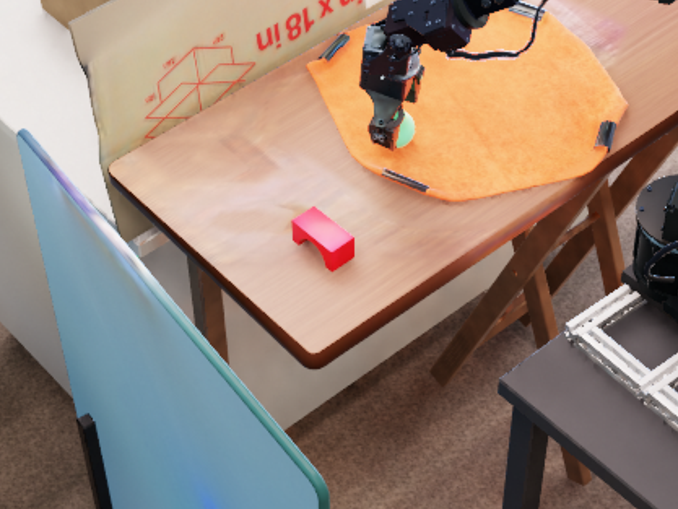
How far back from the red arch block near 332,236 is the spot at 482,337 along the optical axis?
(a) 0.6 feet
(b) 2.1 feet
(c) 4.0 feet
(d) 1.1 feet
(b) 2.1 feet
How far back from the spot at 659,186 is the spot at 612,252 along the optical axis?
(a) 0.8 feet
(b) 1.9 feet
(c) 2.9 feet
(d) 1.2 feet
(b) 1.9 feet
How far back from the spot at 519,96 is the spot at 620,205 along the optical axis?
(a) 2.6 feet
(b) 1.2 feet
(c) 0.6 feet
(b) 1.2 feet
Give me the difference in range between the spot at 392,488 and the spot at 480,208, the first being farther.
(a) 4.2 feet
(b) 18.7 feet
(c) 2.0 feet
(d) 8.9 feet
(c) 2.0 feet
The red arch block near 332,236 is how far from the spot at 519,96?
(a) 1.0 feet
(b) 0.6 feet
(a) 1.0 feet
